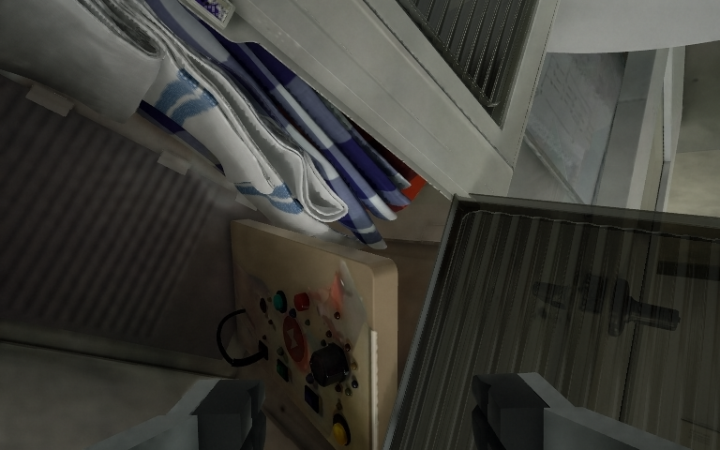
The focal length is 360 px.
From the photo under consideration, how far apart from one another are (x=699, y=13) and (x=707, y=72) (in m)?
1.198

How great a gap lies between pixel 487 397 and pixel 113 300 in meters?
0.388

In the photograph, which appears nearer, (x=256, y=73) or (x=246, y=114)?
(x=256, y=73)

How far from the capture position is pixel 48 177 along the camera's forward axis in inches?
12.56

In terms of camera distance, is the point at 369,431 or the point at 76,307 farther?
the point at 76,307

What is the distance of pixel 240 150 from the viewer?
223 mm

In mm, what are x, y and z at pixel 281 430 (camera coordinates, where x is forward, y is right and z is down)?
(328, -72, 190)

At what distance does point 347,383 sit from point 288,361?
0.096 m

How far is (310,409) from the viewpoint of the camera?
0.289m

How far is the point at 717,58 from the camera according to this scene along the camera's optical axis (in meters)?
1.147

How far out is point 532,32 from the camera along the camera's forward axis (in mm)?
288

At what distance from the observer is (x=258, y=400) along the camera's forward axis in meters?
0.080

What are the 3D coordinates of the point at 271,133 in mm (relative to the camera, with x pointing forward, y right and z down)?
(207, -52, -53)

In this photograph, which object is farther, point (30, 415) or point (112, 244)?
point (112, 244)

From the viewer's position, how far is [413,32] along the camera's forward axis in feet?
0.655

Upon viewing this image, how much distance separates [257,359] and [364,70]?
0.942 ft

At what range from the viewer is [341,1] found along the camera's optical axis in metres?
0.168
